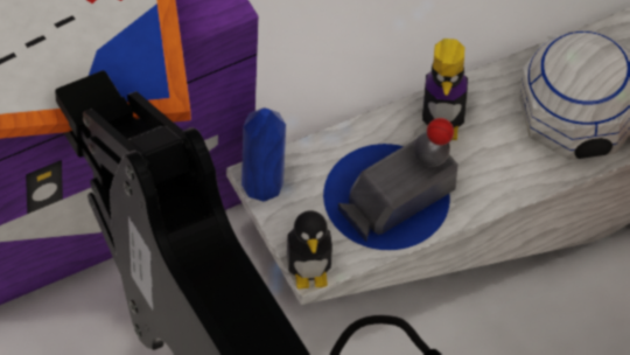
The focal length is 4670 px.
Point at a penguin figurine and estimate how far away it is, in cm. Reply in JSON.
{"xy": [440, 101], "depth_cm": 155.1}
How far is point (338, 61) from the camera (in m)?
1.64
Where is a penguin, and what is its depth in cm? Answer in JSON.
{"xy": [308, 249], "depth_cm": 151.9}
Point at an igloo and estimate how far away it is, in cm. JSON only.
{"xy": [592, 122], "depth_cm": 154.2}
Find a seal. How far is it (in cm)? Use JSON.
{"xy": [383, 200], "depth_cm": 153.3}
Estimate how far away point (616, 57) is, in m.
1.55
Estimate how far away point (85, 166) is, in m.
1.53
